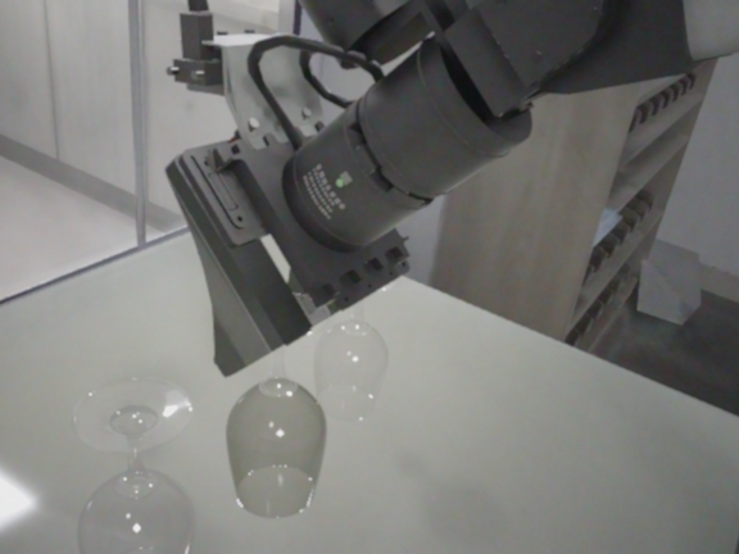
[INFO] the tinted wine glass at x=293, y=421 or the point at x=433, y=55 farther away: tinted wine glass at x=293, y=421
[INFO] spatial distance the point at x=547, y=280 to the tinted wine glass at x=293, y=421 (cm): 117.7
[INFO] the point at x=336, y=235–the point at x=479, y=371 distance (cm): 32.1
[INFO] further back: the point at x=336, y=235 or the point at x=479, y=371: point at x=479, y=371
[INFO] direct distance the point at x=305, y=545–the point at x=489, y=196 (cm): 116.5
